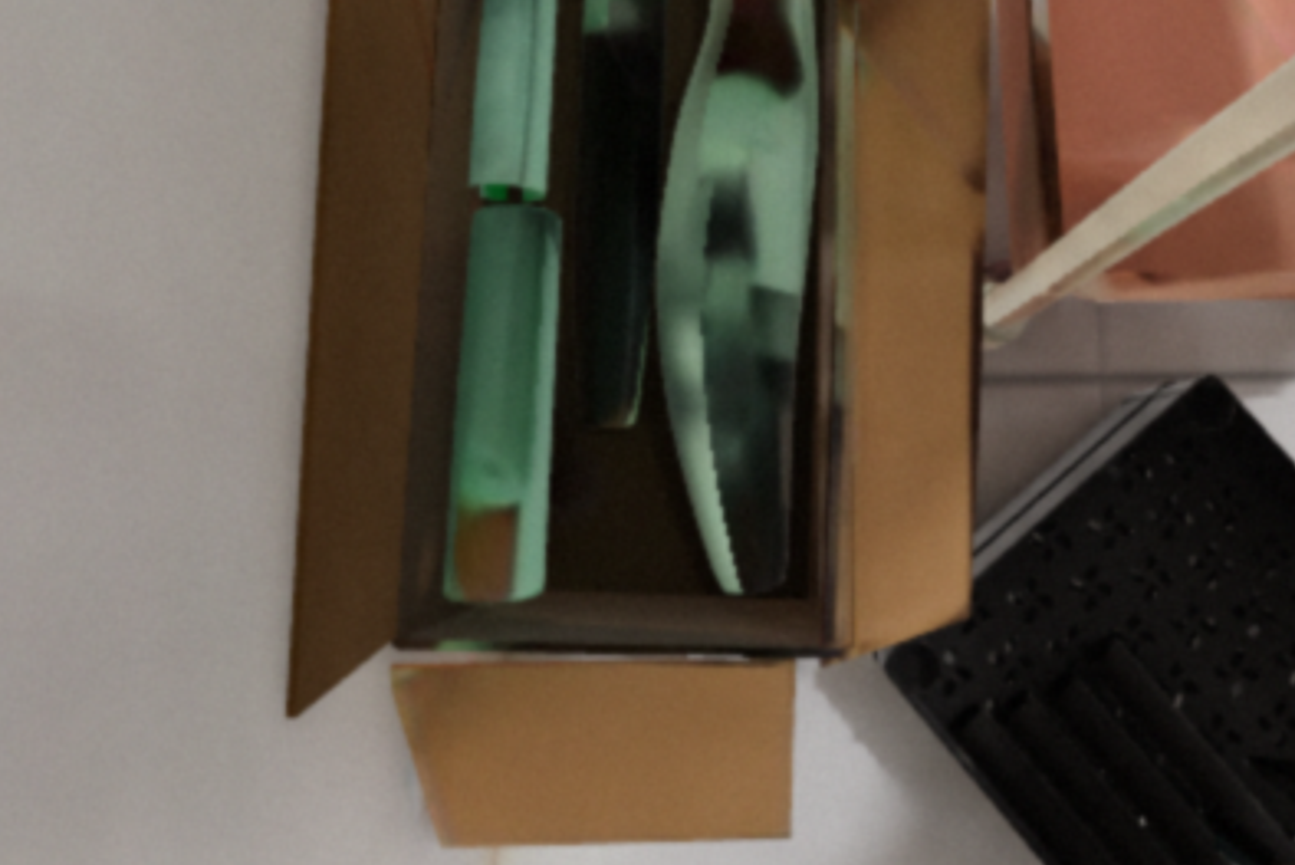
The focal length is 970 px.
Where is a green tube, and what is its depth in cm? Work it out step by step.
Pixel: (511, 429)
Endpoints: (493, 601), (512, 204)
Size in the image = √((512 - 493)² + (601 - 204)²) = 397 px
Physical size ≈ 15.2 cm
Depth = focal length × physical size / size in the image = 970 × 15.2 / 397 = 37.1 cm
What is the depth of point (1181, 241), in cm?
44.5
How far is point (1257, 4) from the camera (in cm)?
46.9
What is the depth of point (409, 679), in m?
0.327
